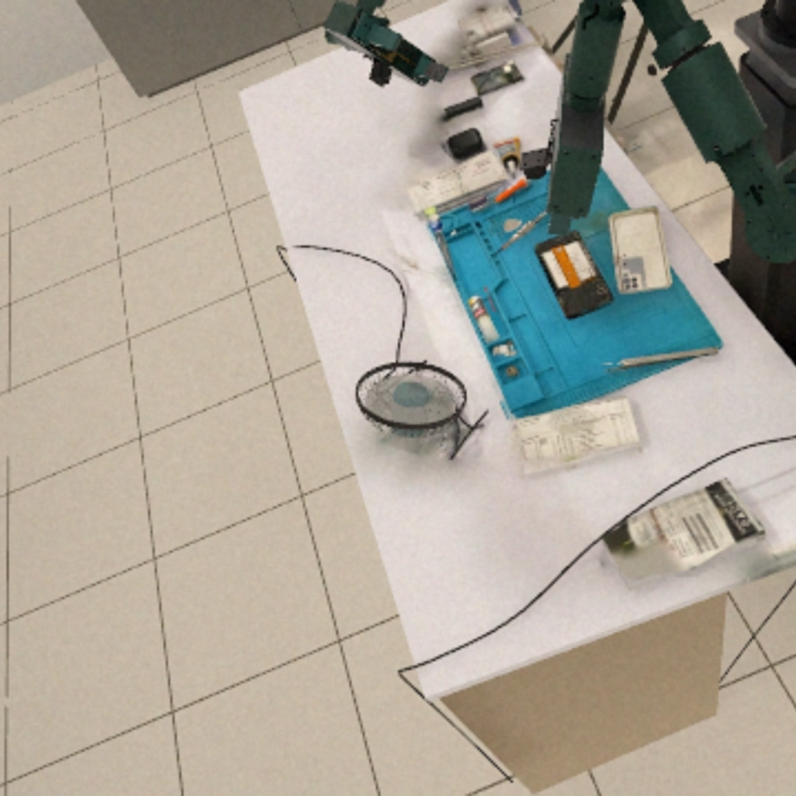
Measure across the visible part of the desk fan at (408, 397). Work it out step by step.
Real size: about 17.7 cm
Endpoints: (360, 377), (477, 426)
Size in the image = sqrt((477 - 360)^2 + (426 - 377)^2) = 127 px
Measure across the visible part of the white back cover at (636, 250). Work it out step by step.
Real size: about 7.9 cm
Endpoints: (612, 254), (665, 246)
Size in the image = sqrt((665 - 612)^2 + (254 - 246)^2) = 54 px
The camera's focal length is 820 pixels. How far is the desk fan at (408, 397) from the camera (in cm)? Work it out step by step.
Distance from the camera = focal length * real size / size in the image = 820 * 17.7 / 127 = 114.3 cm
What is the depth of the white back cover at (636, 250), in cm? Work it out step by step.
Distance from the camera = focal length * real size / size in the image = 820 * 7.9 / 54 = 120.0 cm
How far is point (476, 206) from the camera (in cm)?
137.2
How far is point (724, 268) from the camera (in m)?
1.663
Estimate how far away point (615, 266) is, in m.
1.232
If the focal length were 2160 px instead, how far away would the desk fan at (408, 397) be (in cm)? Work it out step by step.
Distance from the camera = focal length * real size / size in the image = 2160 * 17.7 / 127 = 301.0 cm
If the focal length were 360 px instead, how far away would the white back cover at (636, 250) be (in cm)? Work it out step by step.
Distance from the camera = focal length * real size / size in the image = 360 * 7.9 / 54 = 52.7 cm
